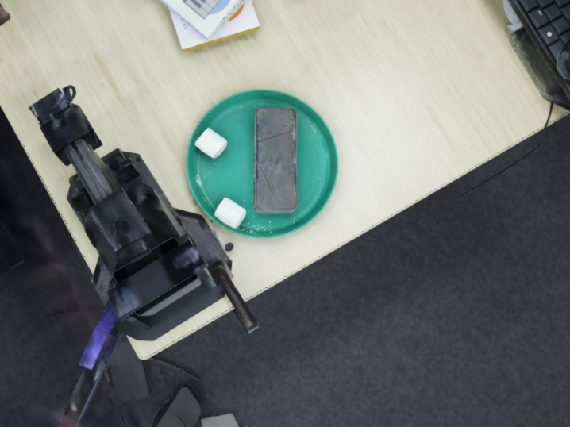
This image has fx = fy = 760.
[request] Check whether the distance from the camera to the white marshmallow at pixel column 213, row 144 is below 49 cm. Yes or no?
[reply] No
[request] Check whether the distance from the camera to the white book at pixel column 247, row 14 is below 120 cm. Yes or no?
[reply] Yes
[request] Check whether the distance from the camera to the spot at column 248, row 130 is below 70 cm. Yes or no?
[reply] No
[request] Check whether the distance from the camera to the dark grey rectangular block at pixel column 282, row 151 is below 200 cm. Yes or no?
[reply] Yes
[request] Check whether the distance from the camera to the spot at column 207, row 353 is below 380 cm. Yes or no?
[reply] Yes
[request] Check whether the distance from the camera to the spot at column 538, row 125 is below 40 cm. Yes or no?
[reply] No
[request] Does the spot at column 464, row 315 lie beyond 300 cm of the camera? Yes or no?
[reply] No
